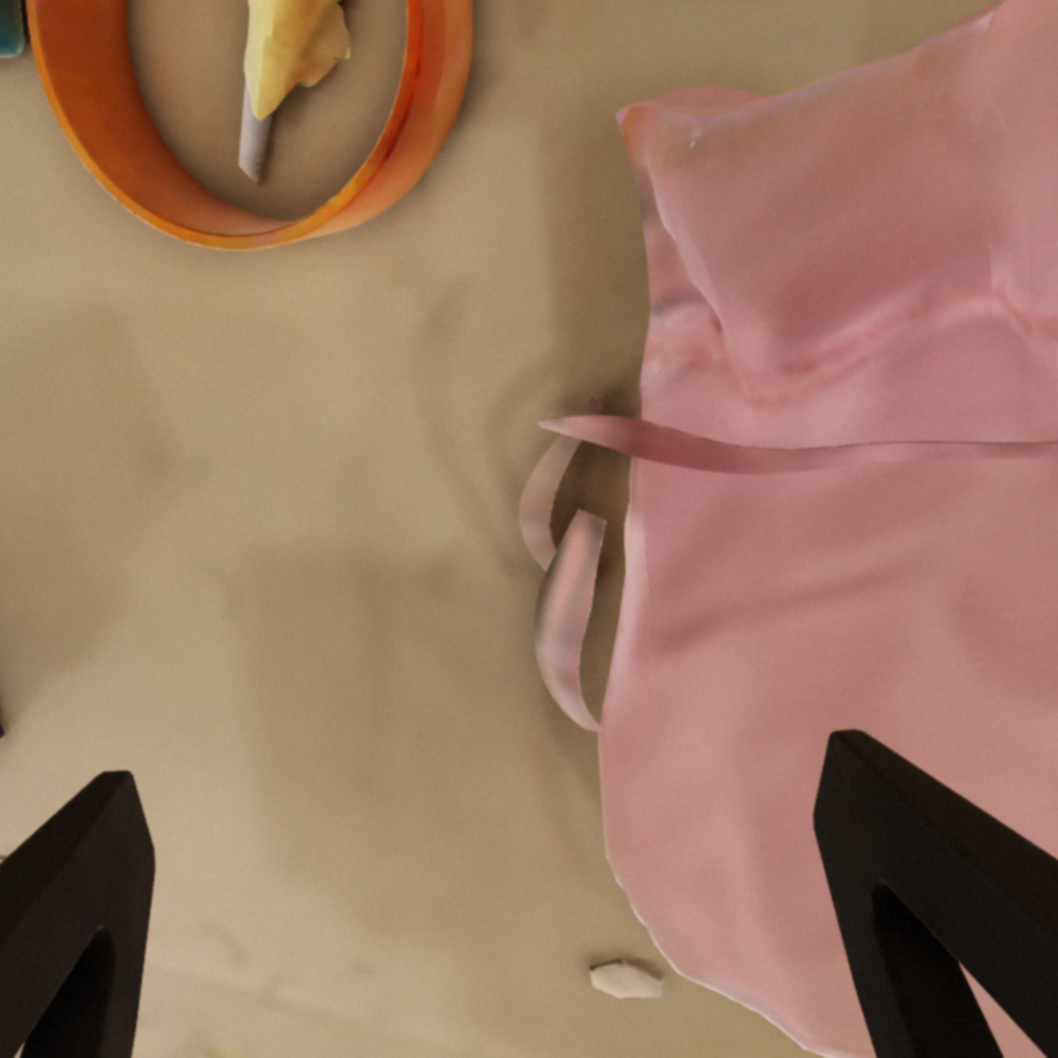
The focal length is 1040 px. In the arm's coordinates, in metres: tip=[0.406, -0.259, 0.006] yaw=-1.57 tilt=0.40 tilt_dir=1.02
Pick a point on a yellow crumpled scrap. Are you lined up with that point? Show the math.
Yellow crumpled scrap: at (302, 26)
Spot straight below the gripper: (566, 627)
Gap right in the picture ≈ -0.037 m
Gap up in the picture ≈ 0.079 m
Picture right, in the arm's axes = (cos(yaw), sin(yaw)) = (cos(-1.57), sin(-1.57)) = (0.001, -1.000)
Picture up, in the arm's axes = (-sin(yaw), cos(yaw)) = (1.000, 0.001)
Move = gap right × picture right + gap up × picture up = -0.037 × (0.001, -1.000) + 0.079 × (1.000, 0.001) = (0.079, 0.037) m
New position = tip + move = (0.406, -0.259) + (0.079, 0.037) = (0.485, -0.222) m
Distance to move = √(0.079² + 0.037²) = 0.087 m
Lined up (within 0.02 m)? 0.087 ≥ 0.02, so no
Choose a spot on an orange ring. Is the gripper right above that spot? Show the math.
Orange ring: at (77, 69)
Spot straight below the gripper: (566, 627)
Gap right in the picture ≈ -0.070 m
Gap up in the picture ≈ 0.075 m
Picture right, in the arm's axes = (cos(yaw), sin(yaw)) = (cos(-1.57), sin(-1.57)) = (0.001, -1.000)
Picture up, in the arm's axes = (-sin(yaw), cos(yaw)) = (1.000, 0.001)
Move = gap right × picture right + gap up × picture up = -0.070 × (0.001, -1.000) + 0.075 × (1.000, 0.001) = (0.075, 0.070) m
New position = tip + move = (0.406, -0.259) + (0.075, 0.070) = (0.481, -0.189) m
Distance to move = √(0.075² + 0.070²) = 0.103 m
Lined up (within 0.02 m)? 0.103 ≥ 0.02, so no
